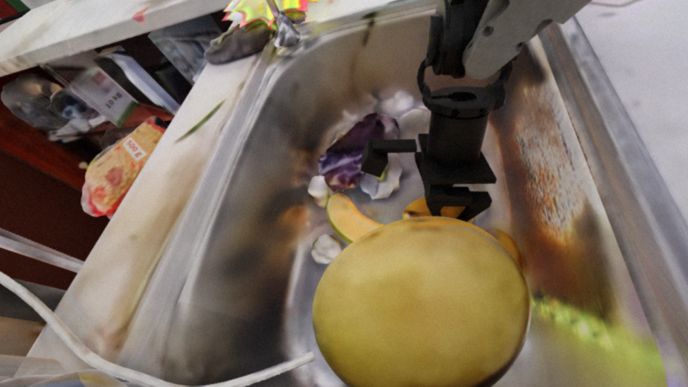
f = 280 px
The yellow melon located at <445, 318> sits 21 centimeters from the camera.
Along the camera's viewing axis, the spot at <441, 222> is 27 centimeters out.
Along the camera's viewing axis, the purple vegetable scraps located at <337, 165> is 46 centimeters out.
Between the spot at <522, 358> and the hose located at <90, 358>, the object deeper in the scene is the spot at <522, 358>.
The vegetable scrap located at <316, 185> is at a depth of 45 centimeters.
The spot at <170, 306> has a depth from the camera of 23 centimeters.
